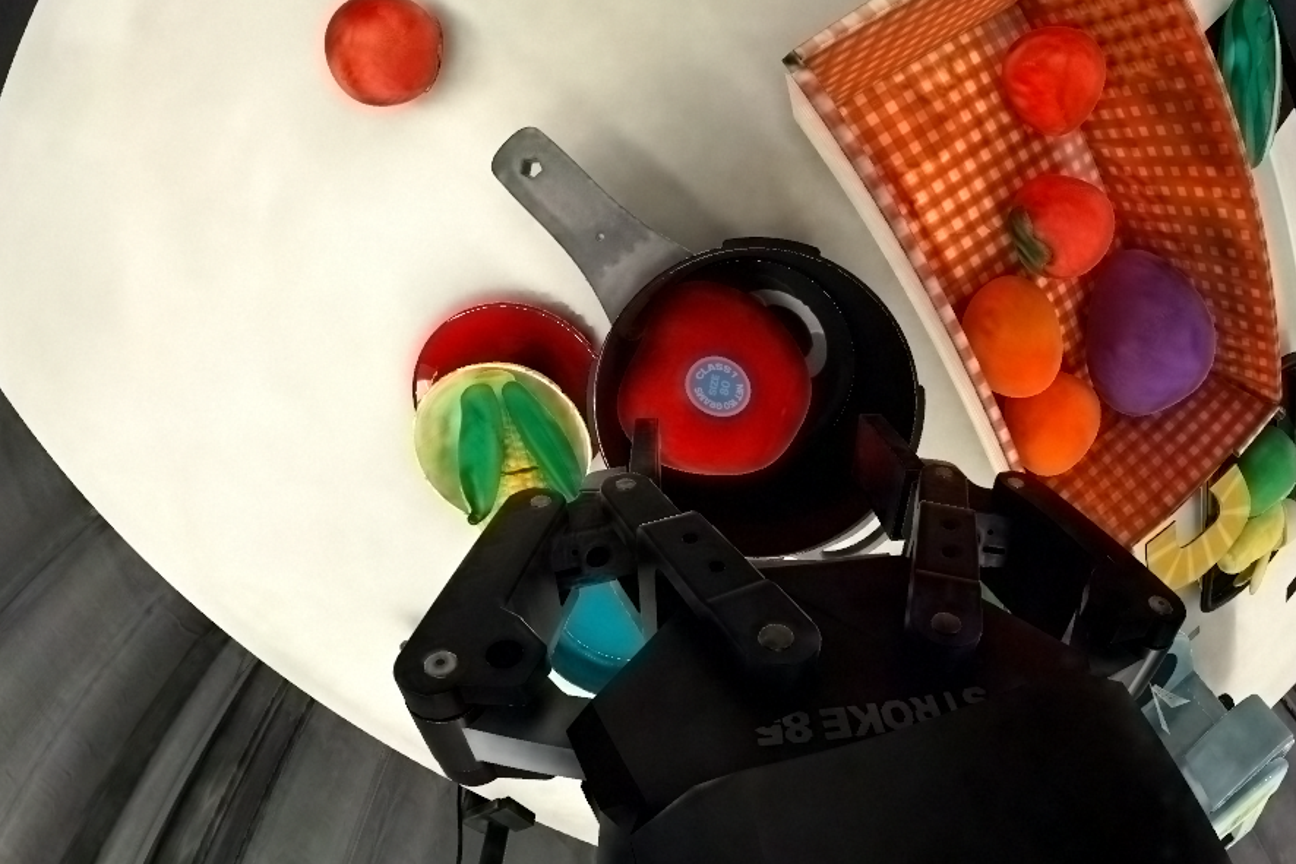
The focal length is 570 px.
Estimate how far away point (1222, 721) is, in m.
0.24
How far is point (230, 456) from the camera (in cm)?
28.6
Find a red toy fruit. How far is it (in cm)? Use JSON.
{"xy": [1061, 91], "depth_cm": 15.9}
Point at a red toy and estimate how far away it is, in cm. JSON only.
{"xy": [746, 377], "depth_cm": 19.5}
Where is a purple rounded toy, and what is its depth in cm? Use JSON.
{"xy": [1169, 347], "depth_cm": 18.6}
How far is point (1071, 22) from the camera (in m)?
0.15
